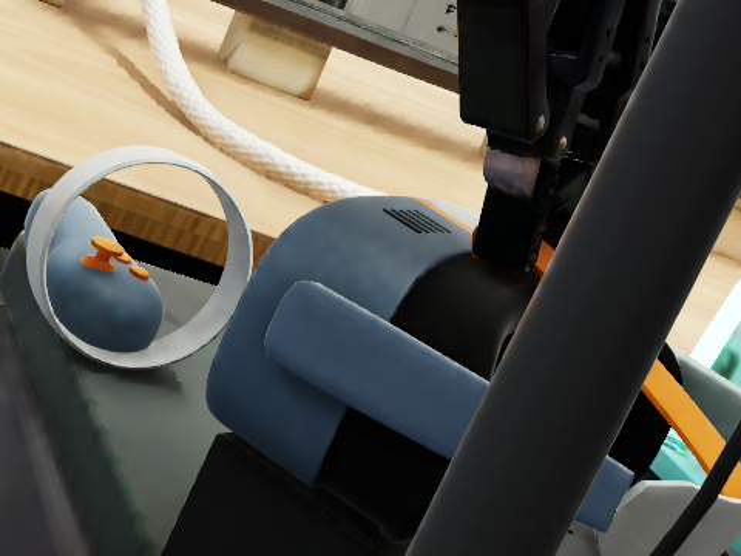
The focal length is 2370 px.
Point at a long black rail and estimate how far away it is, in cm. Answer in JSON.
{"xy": [306, 34], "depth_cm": 153.9}
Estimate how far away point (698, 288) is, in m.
1.594
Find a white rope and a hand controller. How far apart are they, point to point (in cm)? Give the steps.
White rope: at (161, 34), depth ≈ 141.5 cm
Hand controller: at (79, 294), depth ≈ 95.8 cm
Gap across the image ≈ 15.5 cm
Depth gap = 141.5 − 95.8 = 45.7 cm
Distance = √(gap across the image² + depth gap²) = √(15.5² + 45.7²) = 48.3 cm
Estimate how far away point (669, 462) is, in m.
0.973
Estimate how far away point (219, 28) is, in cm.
166.4
